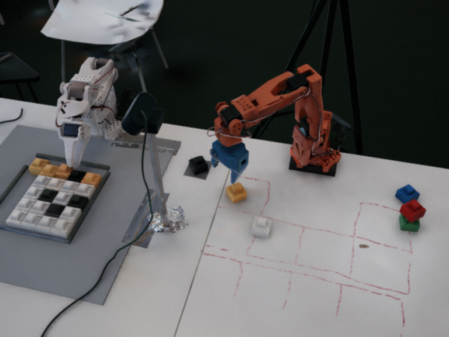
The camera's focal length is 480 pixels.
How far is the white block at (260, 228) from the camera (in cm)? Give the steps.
Physical size ≈ 3.7 cm
Endpoints: (259, 236), (263, 217)
Size in the image = sqrt((263 - 259)^2 + (236 - 217)^2) = 19 px
Distance = focal length * physical size / size in the image = 480 * 3.7 / 19 = 93.5 cm
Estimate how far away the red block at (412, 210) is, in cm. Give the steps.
Physical size ≈ 3.8 cm
Endpoints: (405, 203), (420, 218)
Size in the image = sqrt((420 - 405)^2 + (218 - 203)^2) = 21 px
Distance = focal length * physical size / size in the image = 480 * 3.8 / 21 = 86.9 cm
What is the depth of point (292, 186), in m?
1.023
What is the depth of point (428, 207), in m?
0.982
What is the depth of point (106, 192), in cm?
101.3
